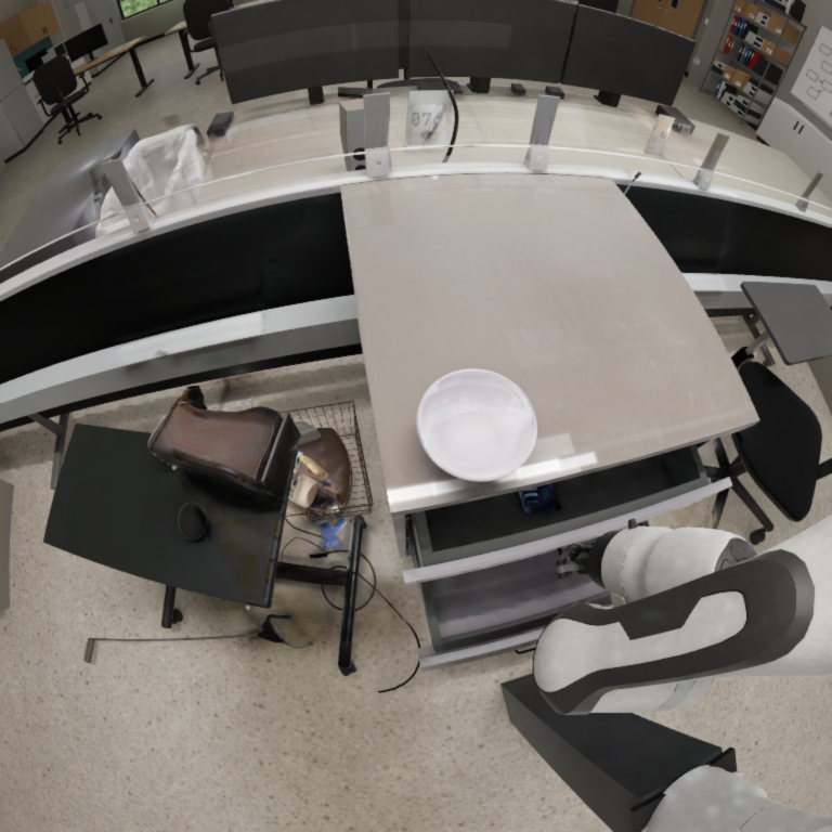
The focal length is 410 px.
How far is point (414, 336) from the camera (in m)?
0.560
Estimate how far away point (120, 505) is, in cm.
68.7
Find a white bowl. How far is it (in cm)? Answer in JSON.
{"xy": [481, 429], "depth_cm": 49.2}
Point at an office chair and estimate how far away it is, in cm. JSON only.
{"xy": [789, 430], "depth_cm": 94.6}
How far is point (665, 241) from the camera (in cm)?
103.3
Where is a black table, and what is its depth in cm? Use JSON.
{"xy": [118, 470], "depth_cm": 71.8}
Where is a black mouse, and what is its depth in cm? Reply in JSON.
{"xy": [191, 516], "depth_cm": 65.0}
